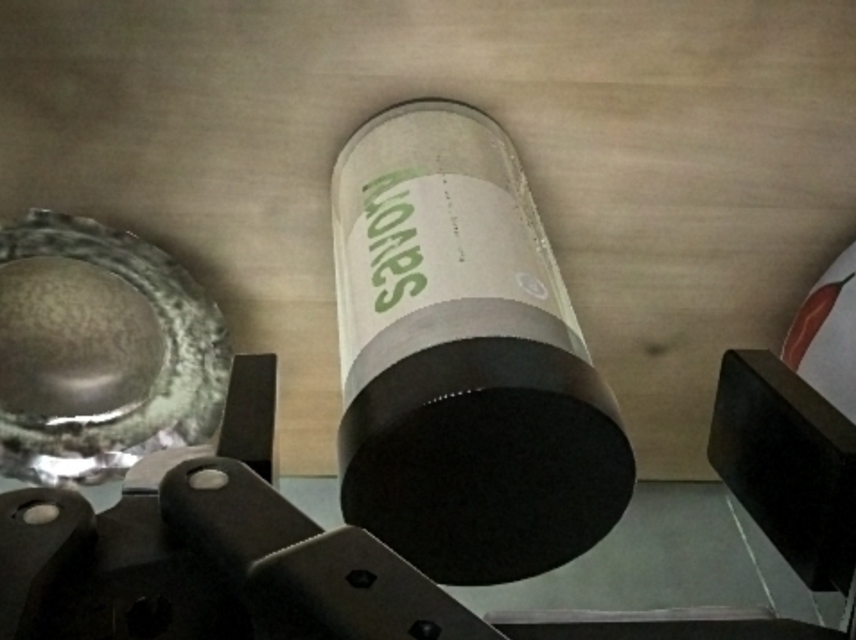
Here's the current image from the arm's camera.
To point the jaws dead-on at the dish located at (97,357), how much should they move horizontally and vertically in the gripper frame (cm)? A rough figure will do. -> 9 to the left, then 4 down
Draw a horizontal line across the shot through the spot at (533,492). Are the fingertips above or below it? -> above
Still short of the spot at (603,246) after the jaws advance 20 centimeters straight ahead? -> no
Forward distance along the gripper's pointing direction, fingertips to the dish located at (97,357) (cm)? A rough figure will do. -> 10
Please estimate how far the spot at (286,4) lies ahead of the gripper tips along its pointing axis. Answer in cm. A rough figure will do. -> 8
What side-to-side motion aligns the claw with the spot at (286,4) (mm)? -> 34 to the left
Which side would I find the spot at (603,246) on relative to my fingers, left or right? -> right
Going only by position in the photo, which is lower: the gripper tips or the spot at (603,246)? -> the gripper tips
